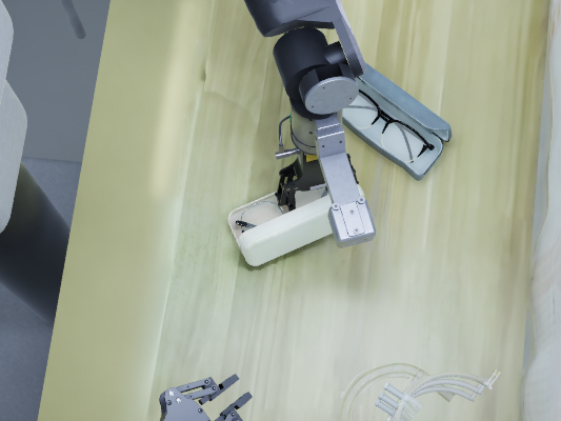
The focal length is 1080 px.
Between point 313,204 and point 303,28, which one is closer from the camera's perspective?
point 303,28

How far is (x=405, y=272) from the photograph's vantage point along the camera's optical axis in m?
1.360

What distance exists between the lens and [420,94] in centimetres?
143.0

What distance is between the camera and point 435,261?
136.4cm

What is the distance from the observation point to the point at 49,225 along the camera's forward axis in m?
1.436

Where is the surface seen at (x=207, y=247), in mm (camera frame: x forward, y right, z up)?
(1374, -92, -47)

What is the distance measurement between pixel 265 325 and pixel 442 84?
1.308 ft

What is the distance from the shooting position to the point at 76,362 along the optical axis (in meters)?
1.335

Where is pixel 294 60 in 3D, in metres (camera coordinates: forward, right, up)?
(1.118, 0.014, 0.155)

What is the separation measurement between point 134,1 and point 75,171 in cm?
51.4

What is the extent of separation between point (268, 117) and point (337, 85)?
13.12 inches

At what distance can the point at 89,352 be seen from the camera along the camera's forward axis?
1338 mm

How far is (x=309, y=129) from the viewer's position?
3.881 ft

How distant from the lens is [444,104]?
56.12 inches

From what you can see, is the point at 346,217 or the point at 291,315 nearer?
the point at 346,217

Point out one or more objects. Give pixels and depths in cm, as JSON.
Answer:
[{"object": "clear display rack", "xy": [420, 385], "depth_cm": 115.2}]

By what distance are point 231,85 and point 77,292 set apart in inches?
13.29
